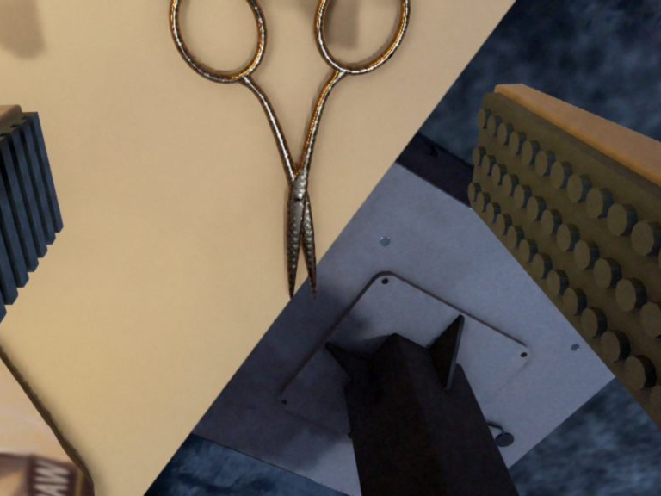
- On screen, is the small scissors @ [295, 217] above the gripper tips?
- No.
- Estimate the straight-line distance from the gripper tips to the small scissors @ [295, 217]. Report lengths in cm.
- 6.7 cm.
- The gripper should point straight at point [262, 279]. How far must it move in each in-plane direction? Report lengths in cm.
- Right 0.0 cm, then down 6.2 cm.
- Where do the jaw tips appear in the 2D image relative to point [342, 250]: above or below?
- Above.
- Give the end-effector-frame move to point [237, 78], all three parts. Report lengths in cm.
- Left 0.5 cm, then up 0.1 cm, then forward 5.2 cm.
